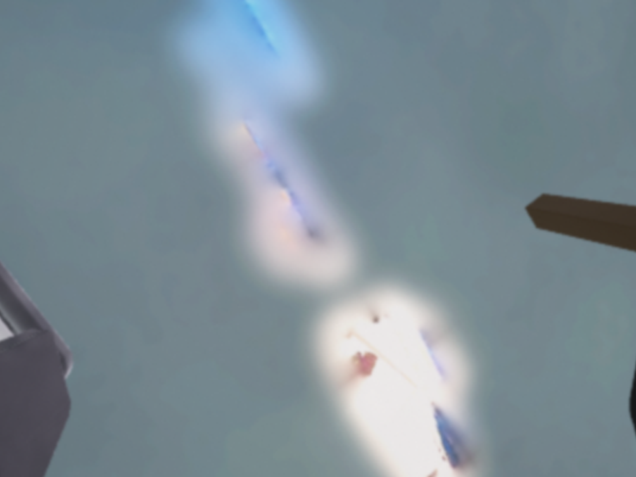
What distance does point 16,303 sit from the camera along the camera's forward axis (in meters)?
0.702

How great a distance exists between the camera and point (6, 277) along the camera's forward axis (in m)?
0.712

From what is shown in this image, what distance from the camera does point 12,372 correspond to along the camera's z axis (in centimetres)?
7.8

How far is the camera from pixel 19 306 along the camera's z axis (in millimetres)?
704

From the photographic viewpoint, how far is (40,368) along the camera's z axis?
8.4cm

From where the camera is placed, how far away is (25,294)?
730mm

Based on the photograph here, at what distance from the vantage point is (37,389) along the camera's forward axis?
8.4cm
